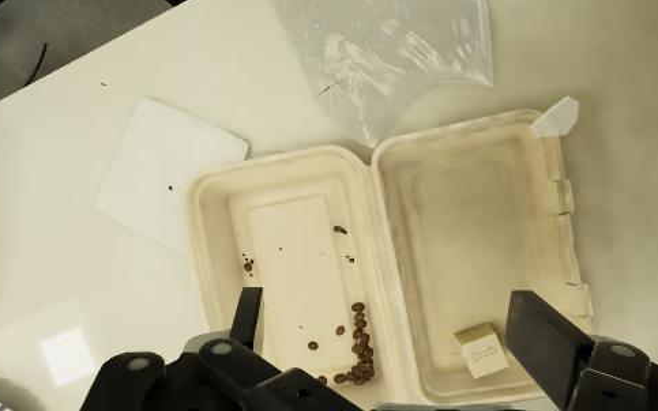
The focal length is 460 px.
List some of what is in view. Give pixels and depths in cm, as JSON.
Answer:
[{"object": "square block", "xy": [481, 350], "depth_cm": 37.1}, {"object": "crumpled clear plastic wrap", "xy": [416, 25], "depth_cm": 37.4}]

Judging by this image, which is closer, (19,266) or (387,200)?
(387,200)

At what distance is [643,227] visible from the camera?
390 millimetres

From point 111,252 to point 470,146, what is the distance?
35.5 cm

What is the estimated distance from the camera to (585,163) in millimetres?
394

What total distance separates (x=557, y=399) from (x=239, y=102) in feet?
1.195

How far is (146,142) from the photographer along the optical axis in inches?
17.19

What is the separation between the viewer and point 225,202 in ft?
1.377

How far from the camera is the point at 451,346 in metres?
0.401

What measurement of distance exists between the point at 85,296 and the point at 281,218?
0.222 metres

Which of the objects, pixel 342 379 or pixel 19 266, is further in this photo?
pixel 19 266

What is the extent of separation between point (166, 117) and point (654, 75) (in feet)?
1.387

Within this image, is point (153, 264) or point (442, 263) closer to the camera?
point (442, 263)

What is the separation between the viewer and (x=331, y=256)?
41.4 cm

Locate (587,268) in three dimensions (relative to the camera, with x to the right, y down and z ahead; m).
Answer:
(0.218, 0.054, 0.396)

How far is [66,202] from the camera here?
451mm

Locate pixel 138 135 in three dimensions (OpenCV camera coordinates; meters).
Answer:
(-0.186, -0.068, 0.437)

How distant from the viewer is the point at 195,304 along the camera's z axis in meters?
0.438
